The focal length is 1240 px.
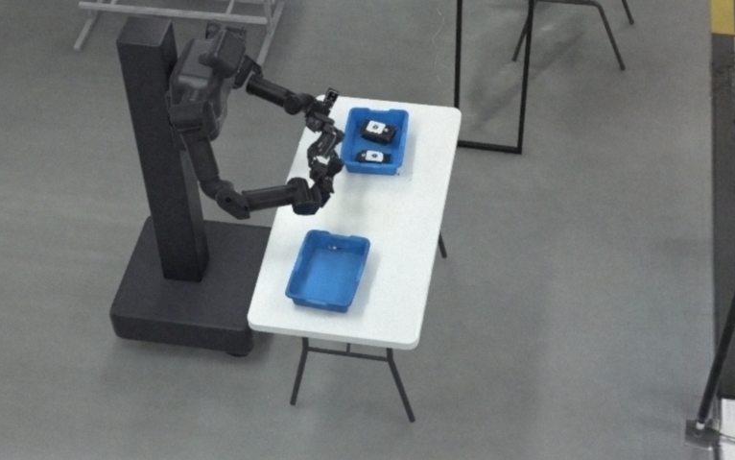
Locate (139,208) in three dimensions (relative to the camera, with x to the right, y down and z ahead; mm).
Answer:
(-1050, -97, 5729)

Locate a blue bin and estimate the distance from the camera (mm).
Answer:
[331,277], 4428 mm

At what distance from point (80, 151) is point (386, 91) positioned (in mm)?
1526

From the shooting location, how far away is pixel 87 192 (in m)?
5.811

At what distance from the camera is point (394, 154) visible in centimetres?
483.6

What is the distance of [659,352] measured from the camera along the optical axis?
16.685 feet

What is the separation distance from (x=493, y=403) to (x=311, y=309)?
1016 millimetres

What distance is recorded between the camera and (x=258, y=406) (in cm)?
497.7

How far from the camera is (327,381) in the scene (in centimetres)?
504.7

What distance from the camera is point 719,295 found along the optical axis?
5275mm

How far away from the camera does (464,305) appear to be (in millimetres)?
5284

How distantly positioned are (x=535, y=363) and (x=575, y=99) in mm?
1621

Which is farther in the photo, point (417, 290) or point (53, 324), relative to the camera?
point (53, 324)

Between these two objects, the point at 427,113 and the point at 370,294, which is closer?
the point at 370,294

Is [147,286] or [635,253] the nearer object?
[147,286]

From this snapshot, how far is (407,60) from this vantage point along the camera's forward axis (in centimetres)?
636.7

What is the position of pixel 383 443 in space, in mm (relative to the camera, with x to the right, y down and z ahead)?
(62, 829, 4843)

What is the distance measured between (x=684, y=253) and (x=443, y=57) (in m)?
1.683
